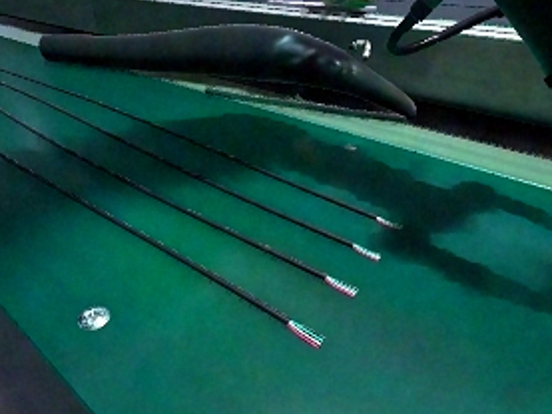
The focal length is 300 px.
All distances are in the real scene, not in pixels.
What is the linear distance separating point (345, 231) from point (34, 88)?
0.441 m

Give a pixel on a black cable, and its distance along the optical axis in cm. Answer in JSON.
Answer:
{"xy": [242, 237], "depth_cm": 17.5}

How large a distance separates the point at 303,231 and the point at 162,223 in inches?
3.51

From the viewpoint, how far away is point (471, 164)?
0.337 metres

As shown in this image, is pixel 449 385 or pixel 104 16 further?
pixel 104 16

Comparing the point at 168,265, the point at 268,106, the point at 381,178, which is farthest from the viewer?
the point at 268,106

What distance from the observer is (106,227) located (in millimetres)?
169

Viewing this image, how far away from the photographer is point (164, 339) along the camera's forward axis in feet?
0.367

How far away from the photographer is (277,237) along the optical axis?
0.186m

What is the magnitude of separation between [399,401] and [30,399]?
1010 mm

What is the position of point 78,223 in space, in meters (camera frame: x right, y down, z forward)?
(-0.122, 0.012, 0.168)

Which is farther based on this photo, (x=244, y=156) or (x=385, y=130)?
(x=385, y=130)

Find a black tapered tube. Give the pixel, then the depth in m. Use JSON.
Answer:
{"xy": [232, 58], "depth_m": 0.469}

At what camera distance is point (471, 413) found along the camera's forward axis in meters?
0.111

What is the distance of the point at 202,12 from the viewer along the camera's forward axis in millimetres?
532

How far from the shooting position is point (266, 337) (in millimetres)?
122

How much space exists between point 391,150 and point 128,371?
1.028ft

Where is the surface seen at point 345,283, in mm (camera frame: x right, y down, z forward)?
(33, 43, 158)

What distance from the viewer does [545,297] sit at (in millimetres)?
177
